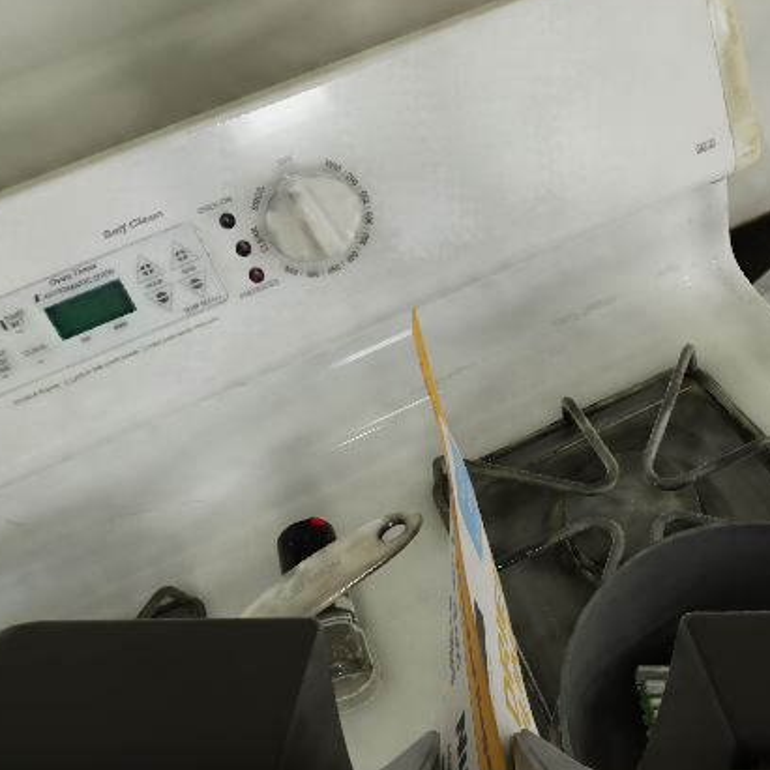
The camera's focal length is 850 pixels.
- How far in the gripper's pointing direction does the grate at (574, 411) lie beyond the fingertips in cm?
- 40 centimetres
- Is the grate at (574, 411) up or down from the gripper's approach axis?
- down
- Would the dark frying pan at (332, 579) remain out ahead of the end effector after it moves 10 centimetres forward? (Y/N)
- Y
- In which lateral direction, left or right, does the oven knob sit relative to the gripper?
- left
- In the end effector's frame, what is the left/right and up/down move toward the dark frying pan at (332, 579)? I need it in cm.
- left 7 centimetres; down 16 centimetres
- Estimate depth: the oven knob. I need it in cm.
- 47 centimetres
